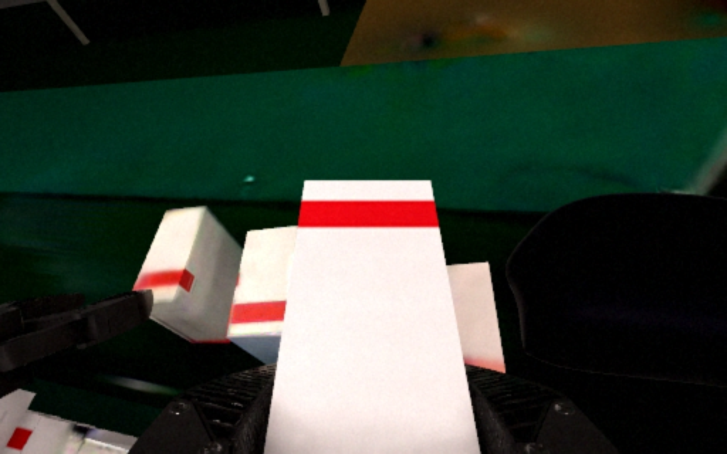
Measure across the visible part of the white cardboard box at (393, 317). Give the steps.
Physical size ≈ 6.2 cm
Edge pixels: (283, 317), (455, 317)
Size in pixels = 455 − 283 = 172 px
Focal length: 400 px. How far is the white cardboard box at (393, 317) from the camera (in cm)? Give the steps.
Distance from the camera = focal length × physical size ÷ size in pixels = 400 × 6.2 ÷ 172 = 14.4 cm
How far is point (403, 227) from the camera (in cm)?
17.3
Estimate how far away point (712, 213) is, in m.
0.39
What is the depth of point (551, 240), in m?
0.42
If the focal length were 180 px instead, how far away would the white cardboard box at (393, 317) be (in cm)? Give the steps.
Distance from the camera = focal length × physical size ÷ size in pixels = 180 × 6.2 ÷ 172 = 6.5 cm
